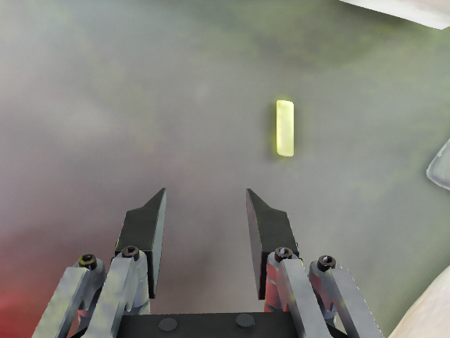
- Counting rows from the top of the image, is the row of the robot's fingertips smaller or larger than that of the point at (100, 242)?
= smaller
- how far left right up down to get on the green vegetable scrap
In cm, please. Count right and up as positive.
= 4.3, 1.1
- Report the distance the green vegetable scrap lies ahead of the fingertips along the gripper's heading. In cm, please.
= 4.5
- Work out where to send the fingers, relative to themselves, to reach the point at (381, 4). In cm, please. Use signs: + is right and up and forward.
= 7.9, 7.7, 3.6
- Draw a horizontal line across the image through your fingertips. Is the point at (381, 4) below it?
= no
